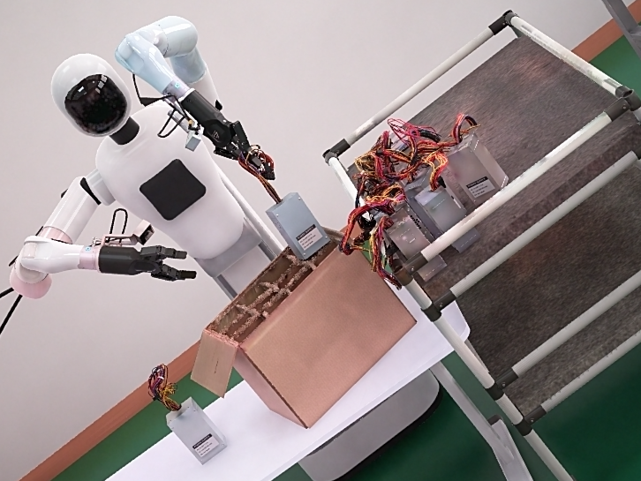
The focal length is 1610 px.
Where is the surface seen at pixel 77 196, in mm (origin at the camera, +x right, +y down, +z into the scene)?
(-672, -122, 4457)

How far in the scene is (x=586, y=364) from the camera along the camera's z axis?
385.6 centimetres

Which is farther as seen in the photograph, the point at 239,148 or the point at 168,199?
the point at 168,199

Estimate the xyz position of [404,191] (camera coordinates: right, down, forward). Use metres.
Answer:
(0.202, -0.118, 3.862)

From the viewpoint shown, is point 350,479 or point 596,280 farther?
point 350,479

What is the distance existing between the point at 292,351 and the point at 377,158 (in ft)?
1.724

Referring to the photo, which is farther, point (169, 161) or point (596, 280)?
point (169, 161)

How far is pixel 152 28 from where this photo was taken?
13.488 feet

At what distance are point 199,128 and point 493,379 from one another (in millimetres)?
943

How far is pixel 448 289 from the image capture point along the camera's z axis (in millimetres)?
3744

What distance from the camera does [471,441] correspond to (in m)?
4.630

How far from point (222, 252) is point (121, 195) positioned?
0.395 meters

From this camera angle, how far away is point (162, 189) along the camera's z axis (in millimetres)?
4453

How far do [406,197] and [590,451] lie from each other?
0.889m

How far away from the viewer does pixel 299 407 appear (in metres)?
3.999

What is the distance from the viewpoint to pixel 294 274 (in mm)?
4149

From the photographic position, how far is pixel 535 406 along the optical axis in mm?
3870
